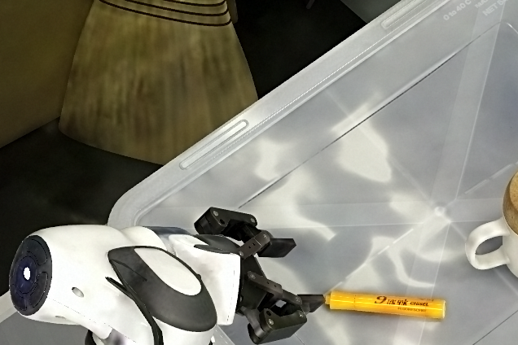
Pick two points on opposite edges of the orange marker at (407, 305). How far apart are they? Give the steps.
Physical size ~ 9.2 cm
Endpoints: (354, 300), (445, 309)
Size in pixels = sqrt((445 - 354)**2 + (309 - 300)**2) = 91 px
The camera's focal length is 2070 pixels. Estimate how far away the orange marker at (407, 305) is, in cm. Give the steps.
Depth = focal length * physical size / size in pixels = 2070 * 9.2 / 91 = 209.3 cm
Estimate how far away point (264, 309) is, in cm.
192.1
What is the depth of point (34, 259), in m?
1.744
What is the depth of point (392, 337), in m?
2.079
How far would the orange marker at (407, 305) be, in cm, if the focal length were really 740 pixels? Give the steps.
Depth = focal length * physical size / size in pixels = 740 * 9.2 / 91 = 74.8 cm
